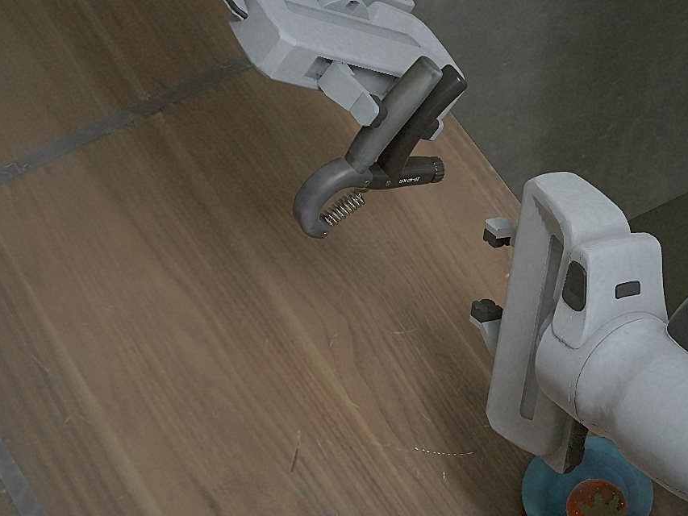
> Please tell me the depth of the spot at pixel x=676, y=156 as seen from the camera. [meters]
3.0
> Checking: how far is the spot at pixel x=439, y=388 from my camera right now, in meters?
1.8
> depth of the hand grip exerciser at x=355, y=168
[meters]
1.6
> Tell me the distance from the viewpoint to the spot at pixel x=127, y=485. [meters]
1.8
> So how far away from us is the spot at pixel x=687, y=289 in this picture, in meters?
2.9
> closer to camera: the spot at pixel x=575, y=318 or the spot at pixel x=187, y=417?
spot at pixel x=575, y=318
> How far does the spot at pixel x=198, y=168 lie from the point of view of this shot, in meters?
2.0
